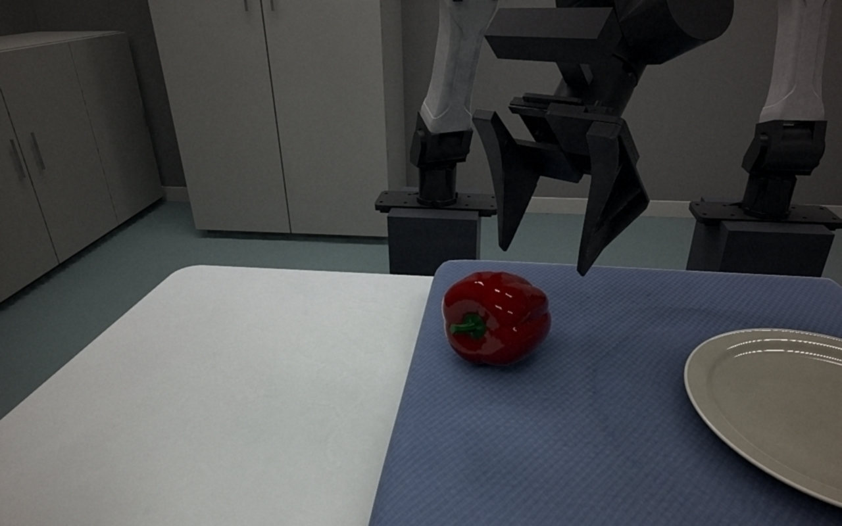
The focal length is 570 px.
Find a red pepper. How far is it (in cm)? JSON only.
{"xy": [477, 332], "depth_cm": 44.9}
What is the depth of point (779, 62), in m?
0.797
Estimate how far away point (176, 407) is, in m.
0.501
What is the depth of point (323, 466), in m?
0.438
